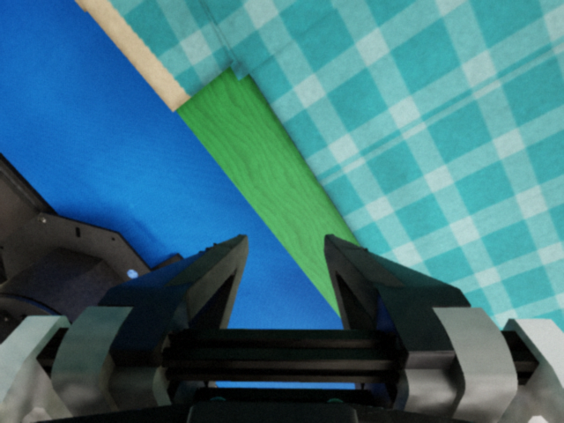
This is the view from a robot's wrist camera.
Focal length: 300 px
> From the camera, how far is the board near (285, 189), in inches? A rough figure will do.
8 in.
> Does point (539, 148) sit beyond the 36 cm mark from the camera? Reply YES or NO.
NO.
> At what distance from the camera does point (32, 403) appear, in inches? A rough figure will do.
3 in.
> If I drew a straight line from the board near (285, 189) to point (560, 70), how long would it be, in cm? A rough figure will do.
16 cm.
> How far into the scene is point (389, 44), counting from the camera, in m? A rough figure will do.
0.16 m.
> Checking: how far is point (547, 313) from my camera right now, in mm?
218 mm.
